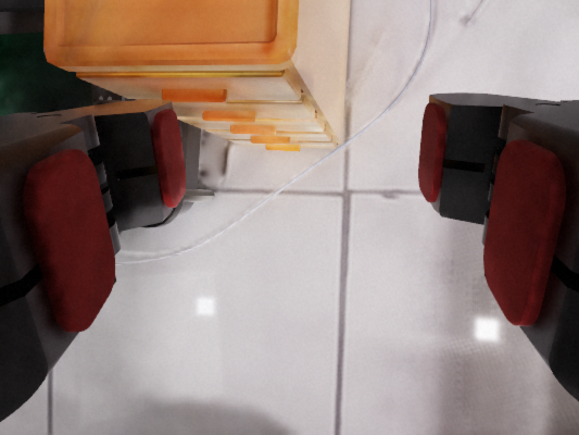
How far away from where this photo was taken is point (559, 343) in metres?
0.064

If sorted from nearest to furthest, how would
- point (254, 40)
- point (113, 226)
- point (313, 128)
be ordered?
point (113, 226)
point (254, 40)
point (313, 128)

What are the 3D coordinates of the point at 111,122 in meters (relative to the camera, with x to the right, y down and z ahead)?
(-0.054, -0.029, 0.122)

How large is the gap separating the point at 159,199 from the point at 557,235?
0.116 meters

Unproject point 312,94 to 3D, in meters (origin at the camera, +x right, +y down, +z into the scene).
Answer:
(0.014, -0.076, 0.244)

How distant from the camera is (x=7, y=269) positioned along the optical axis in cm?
6.2

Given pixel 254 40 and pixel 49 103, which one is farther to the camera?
pixel 49 103

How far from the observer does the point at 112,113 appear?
12.4 cm

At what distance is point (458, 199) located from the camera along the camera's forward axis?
5.12 inches

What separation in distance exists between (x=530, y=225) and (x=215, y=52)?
6.33 inches

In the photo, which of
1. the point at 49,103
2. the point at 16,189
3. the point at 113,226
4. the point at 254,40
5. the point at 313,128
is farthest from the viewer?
the point at 49,103

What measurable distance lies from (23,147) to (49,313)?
3.0 cm

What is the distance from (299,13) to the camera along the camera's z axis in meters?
0.180

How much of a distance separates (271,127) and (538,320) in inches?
11.16

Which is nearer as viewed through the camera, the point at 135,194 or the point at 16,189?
the point at 16,189

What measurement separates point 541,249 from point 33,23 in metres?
0.627

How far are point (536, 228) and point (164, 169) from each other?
11.1cm

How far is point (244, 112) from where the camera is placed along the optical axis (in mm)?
278

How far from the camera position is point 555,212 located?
2.45 inches

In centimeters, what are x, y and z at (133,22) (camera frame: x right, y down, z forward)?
(-7.7, -9.6, 19.7)

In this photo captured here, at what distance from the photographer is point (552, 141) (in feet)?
0.221

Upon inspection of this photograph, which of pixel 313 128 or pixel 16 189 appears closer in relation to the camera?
pixel 16 189

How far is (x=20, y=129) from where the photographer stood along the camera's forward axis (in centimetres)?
8.5
